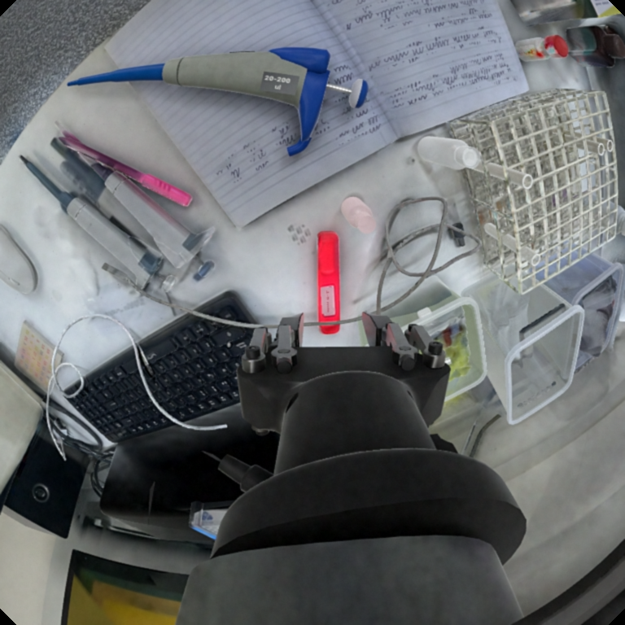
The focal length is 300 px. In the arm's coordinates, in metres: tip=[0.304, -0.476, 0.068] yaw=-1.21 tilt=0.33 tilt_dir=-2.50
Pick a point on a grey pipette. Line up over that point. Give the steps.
Grey pipette: at (146, 267)
Where the gripper would land: (324, 282)
Gap right in the image ≈ -0.167 m
Gap up in the image ≈ 0.035 m
Image right, in the arm's axes = (cos(yaw), sin(yaw)) = (cos(-1.21), sin(-1.21)) = (0.353, -0.936)
Image up, in the arm's axes = (-sin(yaw), cos(yaw)) = (0.936, 0.353)
Move = gap right × image right + gap up × image up = -0.167 × (0.353, -0.936) + 0.035 × (0.936, 0.353) = (-0.026, 0.169) m
Target = tip + move = (0.304, -0.476) + (-0.026, 0.169) = (0.278, -0.307) m
Distance to move = √((-0.026)² + 0.169²) = 0.171 m
Already lined up (within 0.02 m)? 0.171 ≥ 0.02, so no
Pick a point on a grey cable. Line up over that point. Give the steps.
Grey cable: at (390, 253)
Where the gripper would land: (324, 282)
Gap right in the image ≈ 0.061 m
Gap up in the image ≈ 0.031 m
Image right, in the arm's axes = (cos(yaw), sin(yaw)) = (cos(-1.21), sin(-1.21)) = (0.353, -0.936)
Image up, in the arm's axes = (-sin(yaw), cos(yaw)) = (0.936, 0.353)
Move = gap right × image right + gap up × image up = 0.061 × (0.353, -0.936) + 0.031 × (0.936, 0.353) = (0.051, -0.046) m
Target = tip + move = (0.304, -0.476) + (0.051, -0.046) = (0.355, -0.522) m
Distance to move = √(0.051² + (-0.046)²) = 0.069 m
Already lined up (within 0.02 m)? 0.069 ≥ 0.02, so no
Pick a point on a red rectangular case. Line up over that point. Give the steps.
Red rectangular case: at (325, 260)
Where the gripper would land: (324, 282)
Gap right in the image ≈ 0.002 m
Gap up in the image ≈ 0.023 m
Image right, in the arm's axes = (cos(yaw), sin(yaw)) = (cos(-1.21), sin(-1.21)) = (0.353, -0.936)
Image up, in the arm's axes = (-sin(yaw), cos(yaw)) = (0.936, 0.353)
Move = gap right × image right + gap up × image up = 0.002 × (0.353, -0.936) + 0.023 × (0.936, 0.353) = (0.022, 0.006) m
Target = tip + move = (0.304, -0.476) + (0.022, 0.006) = (0.326, -0.470) m
Distance to move = √(0.022² + 0.006²) = 0.023 m
Already lined up (within 0.02 m)? 0.023 ≥ 0.02, so no
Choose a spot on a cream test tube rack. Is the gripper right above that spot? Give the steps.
Cream test tube rack: at (535, 211)
Where the gripper would land: (324, 282)
Gap right in the image ≈ 0.251 m
Gap up in the image ≈ 0.077 m
Image right, in the arm's axes = (cos(yaw), sin(yaw)) = (cos(-1.21), sin(-1.21)) = (0.353, -0.936)
Image up, in the arm's axes = (-sin(yaw), cos(yaw)) = (0.936, 0.353)
Move = gap right × image right + gap up × image up = 0.251 × (0.353, -0.936) + 0.077 × (0.936, 0.353) = (0.161, -0.208) m
Target = tip + move = (0.304, -0.476) + (0.161, -0.208) = (0.465, -0.684) m
Distance to move = √(0.161² + (-0.208)²) = 0.263 m
Lined up (within 0.02 m)? 0.263 ≥ 0.02, so no
